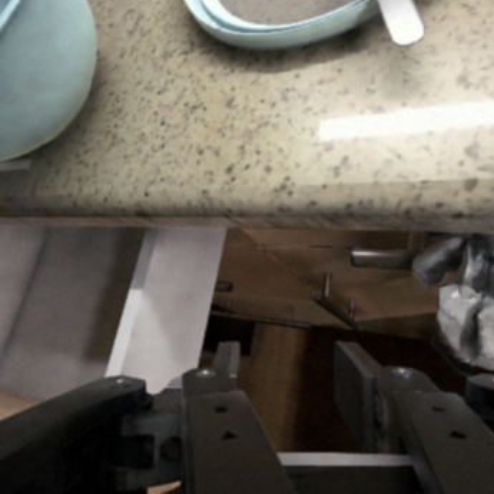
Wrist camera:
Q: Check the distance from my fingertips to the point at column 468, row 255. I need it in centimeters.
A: 10.9 centimeters.
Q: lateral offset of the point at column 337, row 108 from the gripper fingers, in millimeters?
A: Right 27 millimeters.
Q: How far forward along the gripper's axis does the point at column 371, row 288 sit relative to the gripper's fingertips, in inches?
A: 12.3 inches.
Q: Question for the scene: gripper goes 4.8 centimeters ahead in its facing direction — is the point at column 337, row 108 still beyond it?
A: Nope.
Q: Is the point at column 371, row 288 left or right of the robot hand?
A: Right.
